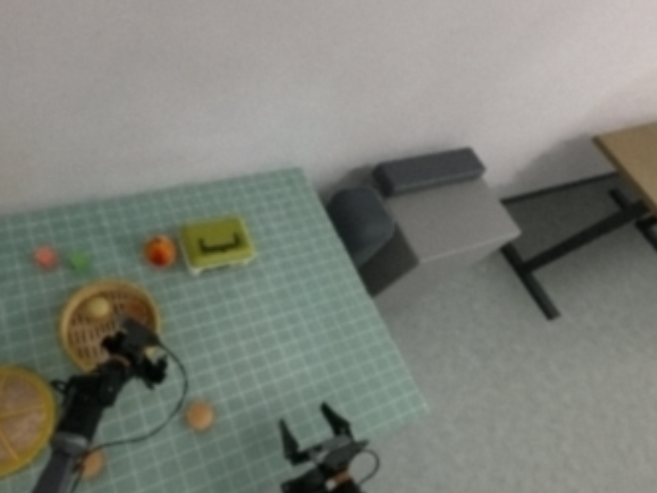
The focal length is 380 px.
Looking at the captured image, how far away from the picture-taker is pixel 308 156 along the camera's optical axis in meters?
1.33

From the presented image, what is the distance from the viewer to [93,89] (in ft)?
2.39

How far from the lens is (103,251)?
0.89 meters

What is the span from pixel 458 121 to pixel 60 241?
142.0 cm

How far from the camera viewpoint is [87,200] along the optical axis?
951 mm

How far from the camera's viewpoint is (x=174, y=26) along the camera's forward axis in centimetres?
73.5

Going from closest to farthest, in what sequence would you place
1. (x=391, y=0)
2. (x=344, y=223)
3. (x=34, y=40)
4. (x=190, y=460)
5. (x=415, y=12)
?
(x=34, y=40) < (x=190, y=460) < (x=391, y=0) < (x=415, y=12) < (x=344, y=223)

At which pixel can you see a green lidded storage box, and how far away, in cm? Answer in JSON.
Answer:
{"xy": [221, 253], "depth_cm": 94.9}

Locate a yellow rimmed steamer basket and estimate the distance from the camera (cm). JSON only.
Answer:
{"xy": [68, 324], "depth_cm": 74.5}

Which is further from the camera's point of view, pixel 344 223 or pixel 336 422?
pixel 344 223

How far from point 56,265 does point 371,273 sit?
114.1 cm

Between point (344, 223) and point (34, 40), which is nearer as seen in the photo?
point (34, 40)

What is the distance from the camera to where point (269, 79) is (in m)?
0.97

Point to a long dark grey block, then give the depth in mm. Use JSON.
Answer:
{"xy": [448, 172], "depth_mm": 1620}

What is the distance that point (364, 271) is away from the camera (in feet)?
5.40

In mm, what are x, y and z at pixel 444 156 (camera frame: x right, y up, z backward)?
(378, 297, -1661)

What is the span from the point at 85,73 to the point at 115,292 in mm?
468

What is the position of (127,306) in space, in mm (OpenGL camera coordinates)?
(-490, -150, -814)

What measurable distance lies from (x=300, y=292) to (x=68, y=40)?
76.7 cm

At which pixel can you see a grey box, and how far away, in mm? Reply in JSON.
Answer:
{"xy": [450, 221], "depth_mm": 1581}

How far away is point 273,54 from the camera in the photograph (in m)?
0.92
